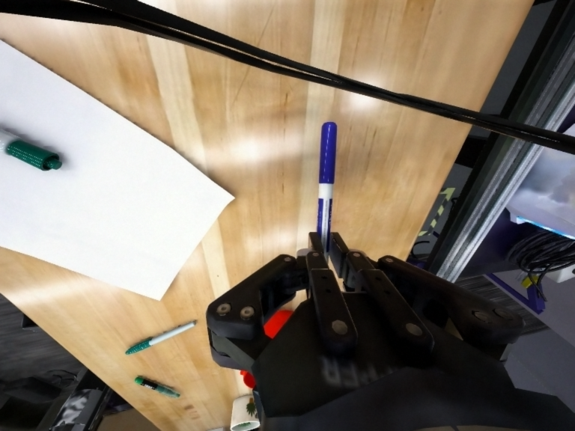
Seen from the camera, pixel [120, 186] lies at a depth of 7.8in.
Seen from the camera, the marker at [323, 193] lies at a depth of 6.0in.
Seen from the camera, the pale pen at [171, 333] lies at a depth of 12.9in.
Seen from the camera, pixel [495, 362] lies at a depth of 2.4in.
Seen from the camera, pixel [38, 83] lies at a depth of 5.8in.
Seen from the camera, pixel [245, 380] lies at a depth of 12.1in.
